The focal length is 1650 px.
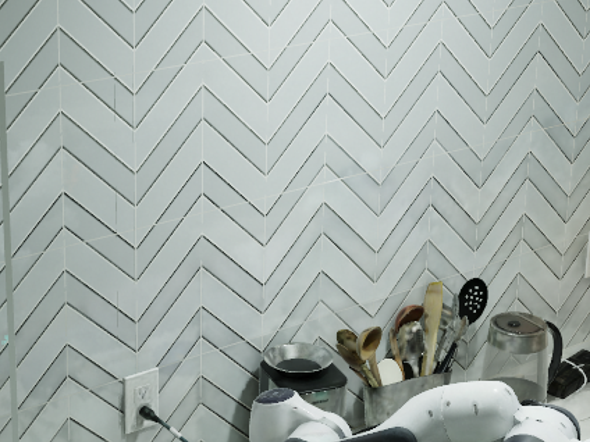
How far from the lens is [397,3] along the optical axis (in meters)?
3.27

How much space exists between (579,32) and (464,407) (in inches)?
50.21

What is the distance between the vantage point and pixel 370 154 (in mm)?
3358

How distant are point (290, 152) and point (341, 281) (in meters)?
0.34

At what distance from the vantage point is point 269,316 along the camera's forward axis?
3.32 meters

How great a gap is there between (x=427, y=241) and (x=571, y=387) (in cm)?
52.2

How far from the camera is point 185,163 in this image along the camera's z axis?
306.5 cm

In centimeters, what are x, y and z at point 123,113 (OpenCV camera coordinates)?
(-30.2, -19.0, 294.2)

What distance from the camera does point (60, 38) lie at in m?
2.81

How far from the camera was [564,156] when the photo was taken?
375.1 cm

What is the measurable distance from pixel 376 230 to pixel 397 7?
0.47m

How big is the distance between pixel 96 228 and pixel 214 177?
0.26m

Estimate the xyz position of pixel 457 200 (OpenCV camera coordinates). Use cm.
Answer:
(35.2, -4.4, 356.6)

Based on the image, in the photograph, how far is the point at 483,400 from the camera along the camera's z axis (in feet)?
8.72

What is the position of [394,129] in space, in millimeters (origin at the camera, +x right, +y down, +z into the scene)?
(204, -187, 3379)

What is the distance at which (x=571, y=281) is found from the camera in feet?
12.84

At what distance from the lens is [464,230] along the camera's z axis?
3610 millimetres

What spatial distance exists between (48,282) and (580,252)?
4.813 ft
